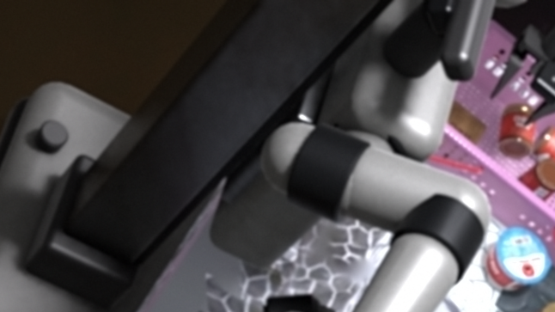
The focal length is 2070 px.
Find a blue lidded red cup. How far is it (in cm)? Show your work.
Location: (515, 244)
Edge pixels: (494, 283), (538, 239)
Apparent span = sqrt((538 - 494)^2 + (283 - 239)^2) = 62 px
True span: about 8.5 cm
Distance from the camera = focal length * true span / apparent span = 2070 * 8.5 / 62 = 283.8 cm
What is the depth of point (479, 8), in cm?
217.8
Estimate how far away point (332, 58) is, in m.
2.260
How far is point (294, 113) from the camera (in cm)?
235.2
